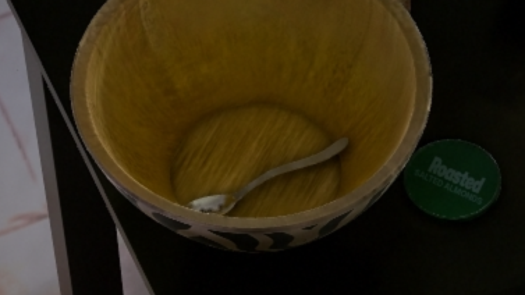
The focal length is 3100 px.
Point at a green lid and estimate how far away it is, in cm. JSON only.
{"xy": [463, 167], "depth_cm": 279.3}
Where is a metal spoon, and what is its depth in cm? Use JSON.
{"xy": [213, 205], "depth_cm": 275.4}
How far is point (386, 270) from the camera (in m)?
2.738
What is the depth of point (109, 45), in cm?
271.9
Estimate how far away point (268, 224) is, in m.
2.581
